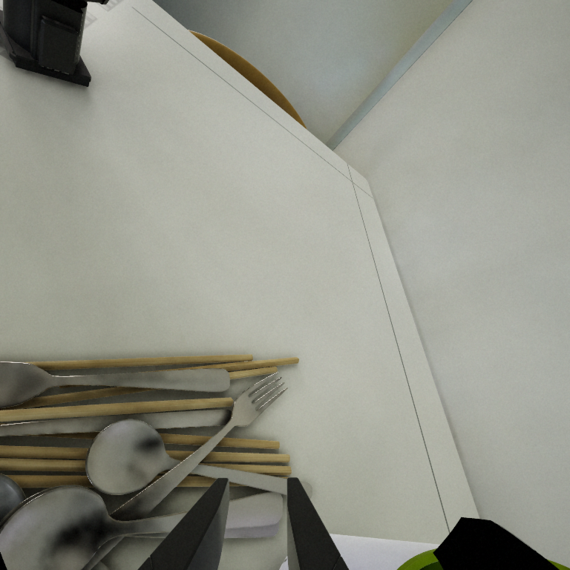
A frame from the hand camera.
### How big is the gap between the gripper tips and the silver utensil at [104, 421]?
11.9 cm

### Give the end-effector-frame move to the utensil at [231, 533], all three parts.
left by 2.6 cm, then down by 9.5 cm, then forward by 7.1 cm

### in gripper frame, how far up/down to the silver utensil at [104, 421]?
down by 1.3 cm

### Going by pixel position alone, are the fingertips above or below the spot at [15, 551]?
above

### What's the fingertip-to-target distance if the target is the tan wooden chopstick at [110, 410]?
11.8 cm

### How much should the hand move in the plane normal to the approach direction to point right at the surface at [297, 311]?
right by 2.5 cm, then up by 1.7 cm

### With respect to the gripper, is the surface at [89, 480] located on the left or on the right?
left

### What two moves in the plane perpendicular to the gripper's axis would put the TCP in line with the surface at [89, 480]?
left by 9.3 cm, then down by 3.2 cm

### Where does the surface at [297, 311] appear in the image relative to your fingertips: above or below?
above

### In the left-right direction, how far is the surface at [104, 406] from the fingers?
left by 10.0 cm

